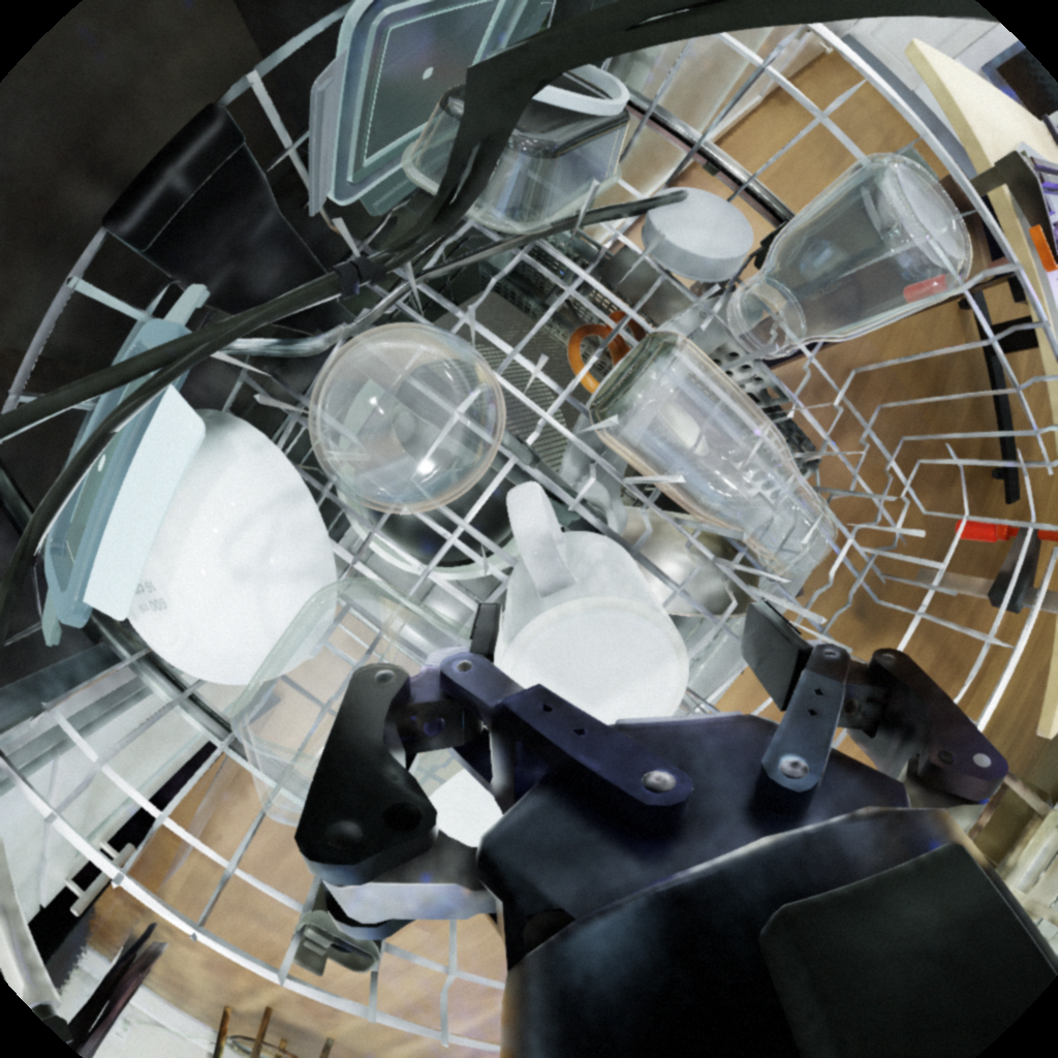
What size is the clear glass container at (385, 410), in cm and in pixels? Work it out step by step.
Physical size ≈ 6.5 cm
Edges: (336, 487), (475, 348)
Apparent size = sqrt((475 - 336)^2 + (487 - 348)^2) = 197 px
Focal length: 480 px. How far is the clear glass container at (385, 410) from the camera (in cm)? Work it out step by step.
Distance from the camera = focal length * physical size / apparent size = 480 * 6.5 / 197 = 15.8 cm
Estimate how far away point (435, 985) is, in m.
0.982
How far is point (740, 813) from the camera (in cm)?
6.6
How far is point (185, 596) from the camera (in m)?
0.178
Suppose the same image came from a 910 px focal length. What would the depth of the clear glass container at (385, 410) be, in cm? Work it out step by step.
Distance from the camera = focal length * physical size / apparent size = 910 * 6.5 / 197 = 30.0 cm
